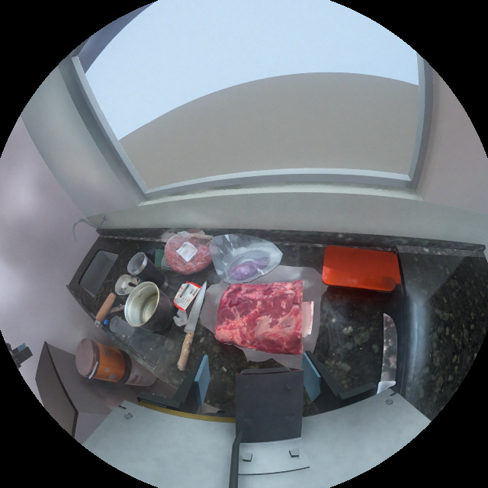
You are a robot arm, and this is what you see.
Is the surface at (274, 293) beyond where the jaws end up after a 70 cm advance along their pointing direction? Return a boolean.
false

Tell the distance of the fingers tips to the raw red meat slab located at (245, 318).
33.4 cm.

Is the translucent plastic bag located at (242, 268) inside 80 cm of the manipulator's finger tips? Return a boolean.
true

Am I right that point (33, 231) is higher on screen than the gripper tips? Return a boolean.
True.

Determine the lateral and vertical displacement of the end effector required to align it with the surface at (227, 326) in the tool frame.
Left by 5.6 cm, then down by 9.9 cm.

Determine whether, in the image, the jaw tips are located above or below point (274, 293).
Below.

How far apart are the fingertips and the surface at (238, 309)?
About 34.8 cm.

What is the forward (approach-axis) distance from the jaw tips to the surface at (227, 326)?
Approximately 33.1 cm.

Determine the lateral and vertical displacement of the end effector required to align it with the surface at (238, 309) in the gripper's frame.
Left by 2.6 cm, then down by 5.0 cm.

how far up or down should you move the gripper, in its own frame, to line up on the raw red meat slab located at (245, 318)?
Down by 7.1 cm.

